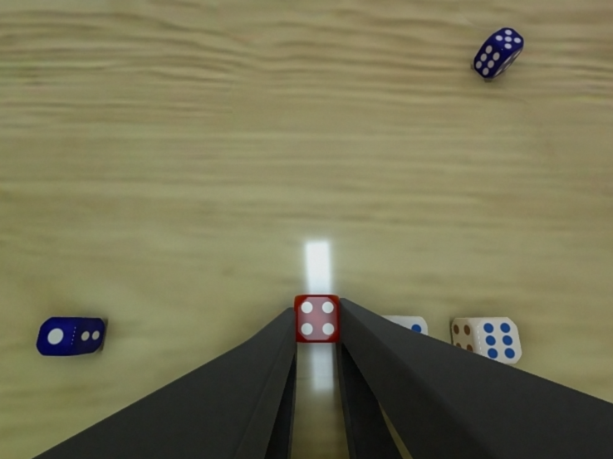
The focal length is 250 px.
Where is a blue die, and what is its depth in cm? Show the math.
Position in the image: (64, 329)
Endpoints: (70, 317), (70, 356)
Size in pixels = 356 − 317 = 39 px
Physical size ≈ 1.2 cm
Depth = focal length × physical size / size in pixels = 250 × 1.2 / 39 = 7.7 cm
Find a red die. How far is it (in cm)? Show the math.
Position in the image: (312, 316)
Endpoints: (316, 294), (316, 342)
Size in pixels = 342 − 294 = 48 px
Physical size ≈ 1.3 cm
Depth = focal length × physical size / size in pixels = 250 × 1.3 / 48 = 6.8 cm
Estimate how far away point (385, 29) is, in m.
0.121
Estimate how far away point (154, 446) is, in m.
0.020
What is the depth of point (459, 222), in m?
0.099
